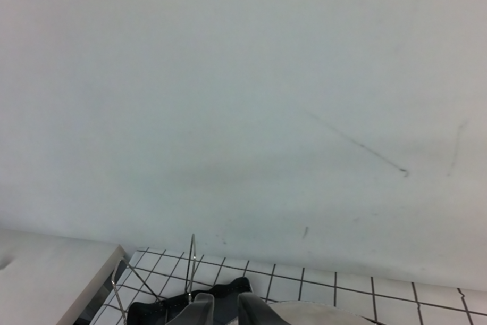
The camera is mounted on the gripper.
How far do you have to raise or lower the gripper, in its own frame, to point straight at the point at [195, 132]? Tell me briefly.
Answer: Move 116 mm up.
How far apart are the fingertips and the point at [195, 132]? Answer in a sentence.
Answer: Measured at the fingertips, my distance to the point at [195, 132] is 255 mm.
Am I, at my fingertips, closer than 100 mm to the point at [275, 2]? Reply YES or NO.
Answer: NO
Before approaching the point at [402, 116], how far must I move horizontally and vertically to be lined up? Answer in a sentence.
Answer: The lateral and vertical move bringing the gripper in line with the point at [402, 116] is 165 mm to the right and 111 mm up.
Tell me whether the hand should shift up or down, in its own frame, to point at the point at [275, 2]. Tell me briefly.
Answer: It's up in the gripper's frame.
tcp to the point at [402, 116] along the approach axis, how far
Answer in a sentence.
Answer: The forward offset of the point at [402, 116] from the gripper's fingertips along the gripper's axis is 129 mm.
